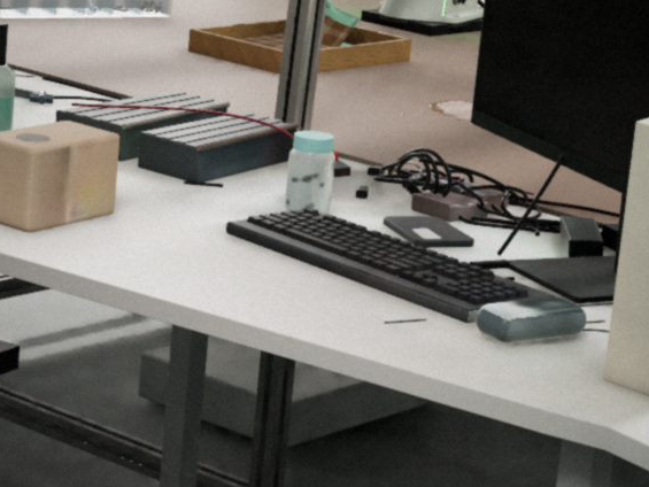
nearer to lens (the point at [518, 415] / the jar @ [317, 159]) = The point at [518, 415].
distance between the jar @ [317, 159] and the keyboard @ [364, 248] = 0.23 meters.
closer one (the point at [556, 411], the point at [265, 257]) = The point at [556, 411].
farther from lens, the point at [641, 402] or the keyboard @ [364, 248] = The keyboard @ [364, 248].
the tissue box @ [71, 190] depth from viewpoint = 2.94 meters.
depth to the point at [338, 362] = 2.56 meters.
